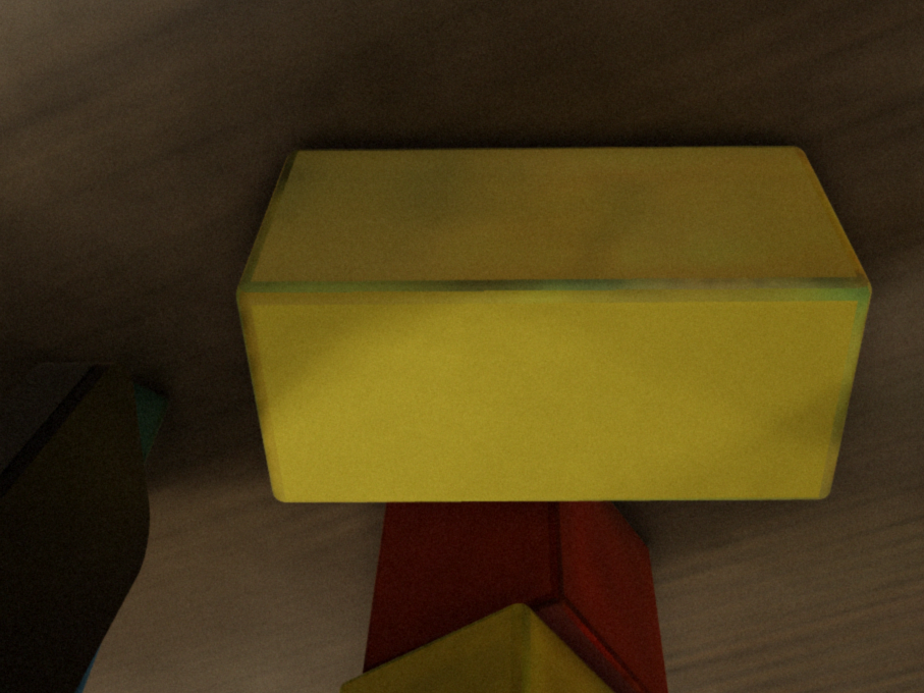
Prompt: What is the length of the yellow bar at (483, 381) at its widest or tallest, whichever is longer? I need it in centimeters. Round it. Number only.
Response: 6

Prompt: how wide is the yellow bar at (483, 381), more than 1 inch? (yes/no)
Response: Yes

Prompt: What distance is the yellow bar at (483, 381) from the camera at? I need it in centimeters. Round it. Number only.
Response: 11

